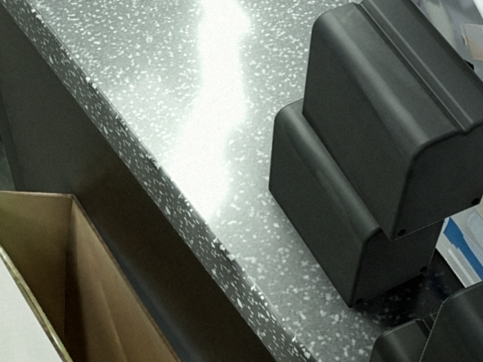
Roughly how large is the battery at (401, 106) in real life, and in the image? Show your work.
Physical size ≈ 9.1 cm
Edges: (333, 8), (471, 207)
Apparent size = sqrt((471 - 333)^2 + (207 - 8)^2) = 242 px
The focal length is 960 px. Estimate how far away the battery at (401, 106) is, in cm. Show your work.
Depth = focal length * physical size / apparent size = 960 * 9.1 / 242 = 36.1 cm
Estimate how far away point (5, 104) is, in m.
0.812
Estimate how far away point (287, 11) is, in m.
0.525
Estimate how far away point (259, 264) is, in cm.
42.5
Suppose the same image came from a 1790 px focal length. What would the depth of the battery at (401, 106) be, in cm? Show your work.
Depth = focal length * physical size / apparent size = 1790 * 9.1 / 242 = 67.3 cm
